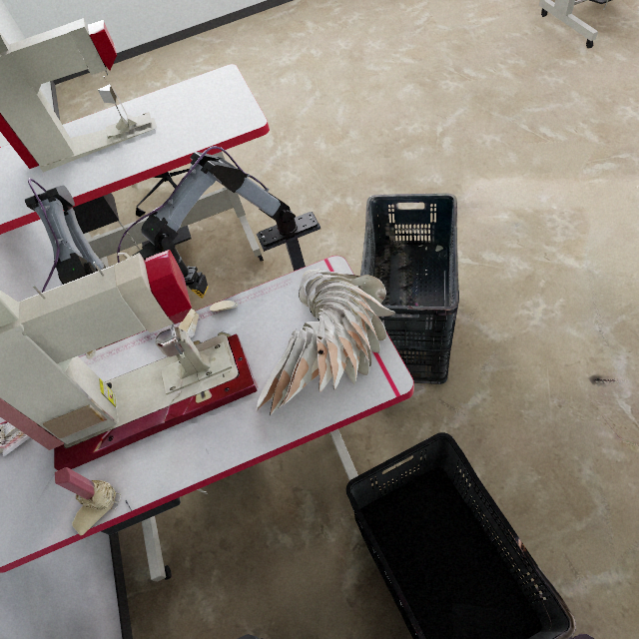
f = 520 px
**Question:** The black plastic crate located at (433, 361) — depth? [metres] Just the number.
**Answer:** 2.10

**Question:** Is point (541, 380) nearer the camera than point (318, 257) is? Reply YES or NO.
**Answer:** YES

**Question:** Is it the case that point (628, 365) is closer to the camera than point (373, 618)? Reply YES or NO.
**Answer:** NO

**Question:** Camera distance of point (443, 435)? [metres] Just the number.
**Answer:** 1.51

